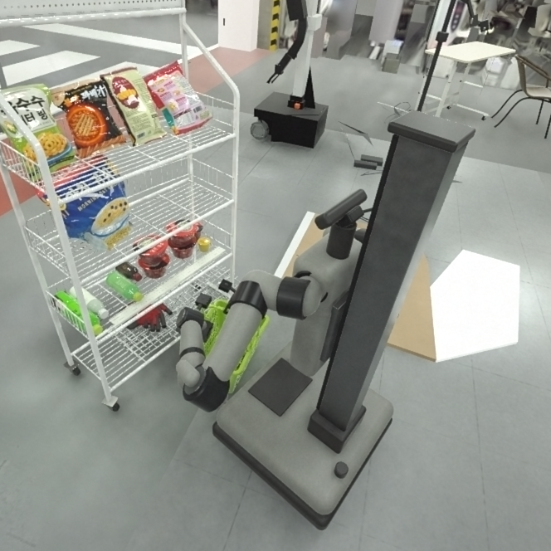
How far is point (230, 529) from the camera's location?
1.318 m

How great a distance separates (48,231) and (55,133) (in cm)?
149.7

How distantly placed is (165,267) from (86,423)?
2.119ft

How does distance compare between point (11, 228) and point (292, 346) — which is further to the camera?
point (11, 228)

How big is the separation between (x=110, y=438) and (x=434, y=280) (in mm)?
1835

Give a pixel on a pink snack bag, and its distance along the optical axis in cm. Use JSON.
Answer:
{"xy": [192, 109], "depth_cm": 138.0}

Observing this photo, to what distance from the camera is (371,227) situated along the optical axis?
874mm

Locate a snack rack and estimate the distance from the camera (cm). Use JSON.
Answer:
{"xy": [83, 12], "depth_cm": 106.7}

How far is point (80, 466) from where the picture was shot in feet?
4.631

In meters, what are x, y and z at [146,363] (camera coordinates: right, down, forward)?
(-0.512, 0.345, 1.619)

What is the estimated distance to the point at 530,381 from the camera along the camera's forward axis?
1881 millimetres

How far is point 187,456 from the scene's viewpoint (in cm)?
147.4

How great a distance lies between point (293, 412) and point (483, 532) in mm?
727

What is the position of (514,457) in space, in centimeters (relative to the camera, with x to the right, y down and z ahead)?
(90.8, 69.1, 159.7)

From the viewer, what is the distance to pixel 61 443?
1.463 m

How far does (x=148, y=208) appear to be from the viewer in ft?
8.706

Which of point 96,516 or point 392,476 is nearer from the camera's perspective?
point 96,516

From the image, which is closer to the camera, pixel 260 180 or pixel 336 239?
pixel 336 239

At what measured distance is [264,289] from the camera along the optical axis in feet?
3.118

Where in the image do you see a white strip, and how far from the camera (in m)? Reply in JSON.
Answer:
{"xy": [150, 299], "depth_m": 1.507}
